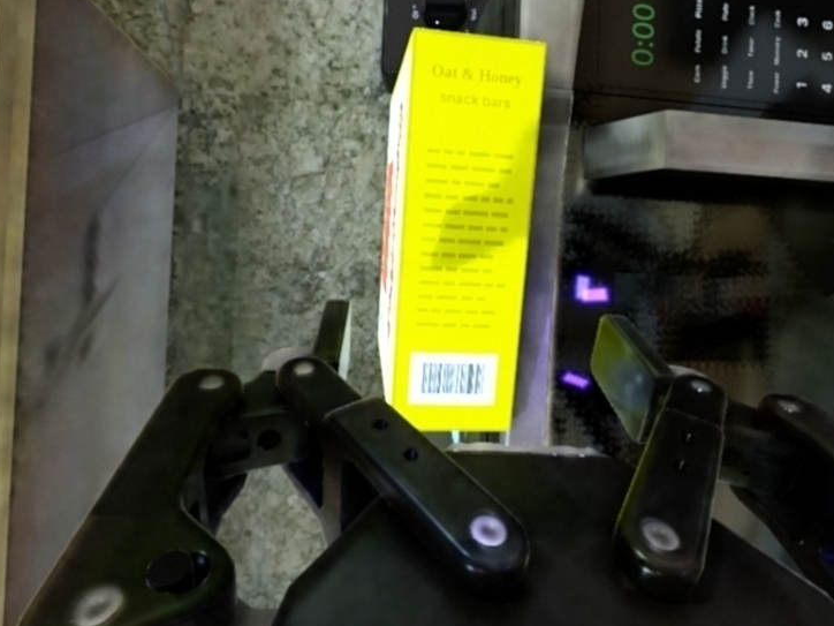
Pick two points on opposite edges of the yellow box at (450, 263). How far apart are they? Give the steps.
Real size: about 15.3 cm
Edges: (434, 431), (472, 34)
Size in pixels = sqrt((472 - 434)^2 + (431 - 34)^2) = 399 px
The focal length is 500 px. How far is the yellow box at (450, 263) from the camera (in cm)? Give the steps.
Distance = focal length * real size / size in pixels = 500 * 15.3 / 399 = 19.2 cm
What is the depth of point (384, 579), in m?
0.070
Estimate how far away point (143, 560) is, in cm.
6.6
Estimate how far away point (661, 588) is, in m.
0.068
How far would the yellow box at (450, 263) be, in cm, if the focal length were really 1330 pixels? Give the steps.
Distance = focal length * real size / size in pixels = 1330 * 15.3 / 399 = 51.0 cm
